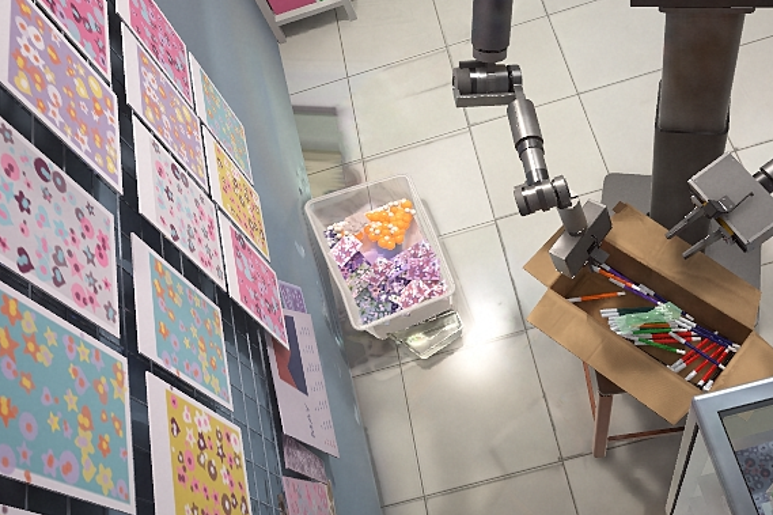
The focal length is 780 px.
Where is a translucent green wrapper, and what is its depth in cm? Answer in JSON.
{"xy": [628, 322], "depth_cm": 181.3}
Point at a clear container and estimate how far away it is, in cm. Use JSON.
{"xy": [423, 339], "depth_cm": 246.8}
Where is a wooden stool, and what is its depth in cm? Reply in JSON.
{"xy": [599, 427], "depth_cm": 197.7}
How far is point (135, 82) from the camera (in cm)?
134.0
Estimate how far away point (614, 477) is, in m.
2.15
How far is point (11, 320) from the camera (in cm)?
78.0
